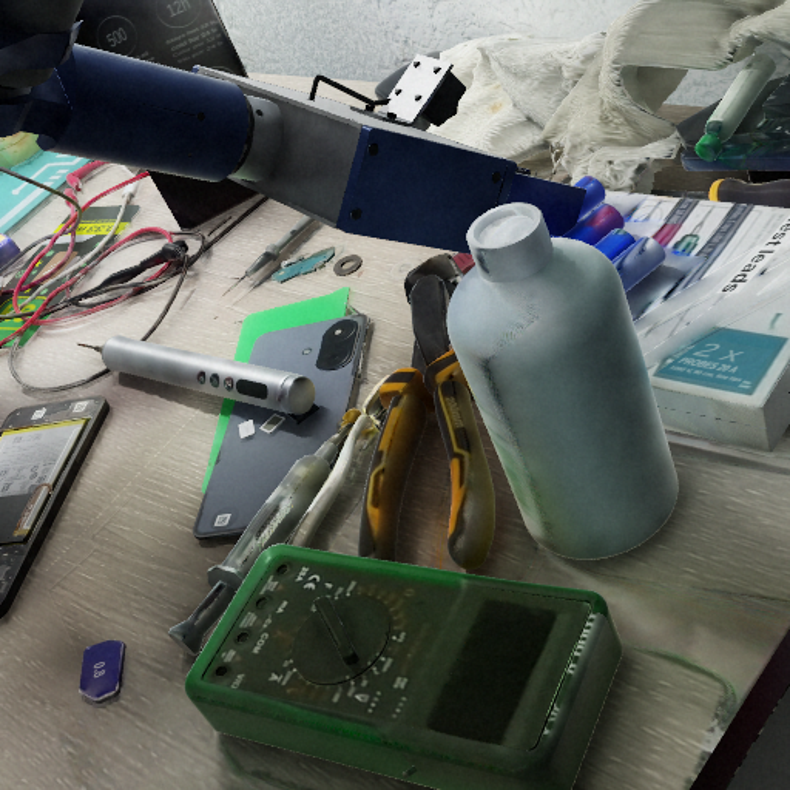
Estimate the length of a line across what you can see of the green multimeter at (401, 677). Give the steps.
Actual span ≈ 8.7 cm
Edges: (387, 775), (419, 566)
Span in the image = √((419 − 387)² + (775 − 566)²) = 211 px
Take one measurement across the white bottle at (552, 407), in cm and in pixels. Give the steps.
Actual span ≈ 6.8 cm
Edges: (487, 431), (648, 373)
Span in the image = √((648 − 487)² + (431 − 373)²) = 171 px
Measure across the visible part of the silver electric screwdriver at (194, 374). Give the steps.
Actual span ≈ 2.1 cm
Edges: (191, 388), (200, 353)
Span in the image = √((200 − 191)² + (388 − 353)²) = 36 px
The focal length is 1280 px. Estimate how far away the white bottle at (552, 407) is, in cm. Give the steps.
Distance = focal length × actual span ÷ span in the image = 1280 × 6.8 ÷ 171 = 50.9 cm
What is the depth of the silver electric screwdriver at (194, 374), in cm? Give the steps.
Distance = focal length × actual span ÷ span in the image = 1280 × 2.1 ÷ 36 = 74.7 cm
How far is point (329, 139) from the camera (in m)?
0.531
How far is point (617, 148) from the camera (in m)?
0.731
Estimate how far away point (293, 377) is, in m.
0.681
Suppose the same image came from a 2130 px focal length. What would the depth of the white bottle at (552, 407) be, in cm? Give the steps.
Distance = focal length × actual span ÷ span in the image = 2130 × 6.8 ÷ 171 = 84.7 cm
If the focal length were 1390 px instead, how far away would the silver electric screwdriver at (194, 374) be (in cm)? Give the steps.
Distance = focal length × actual span ÷ span in the image = 1390 × 2.1 ÷ 36 = 81.1 cm
